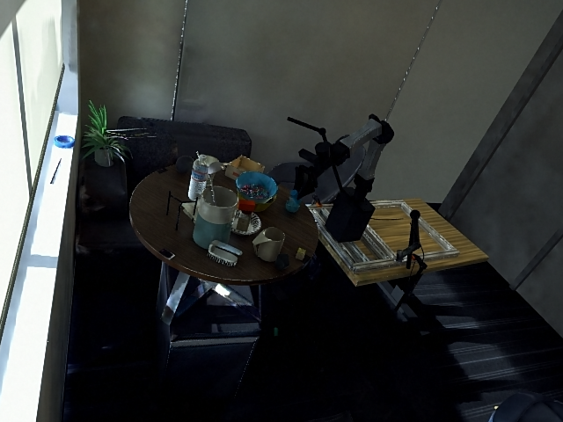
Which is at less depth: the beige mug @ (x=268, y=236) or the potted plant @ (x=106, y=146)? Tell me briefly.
Looks like the beige mug.
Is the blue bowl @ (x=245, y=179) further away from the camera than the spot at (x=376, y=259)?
No
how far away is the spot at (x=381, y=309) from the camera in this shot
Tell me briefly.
Around 292 cm.
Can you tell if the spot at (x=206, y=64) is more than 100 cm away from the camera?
Yes
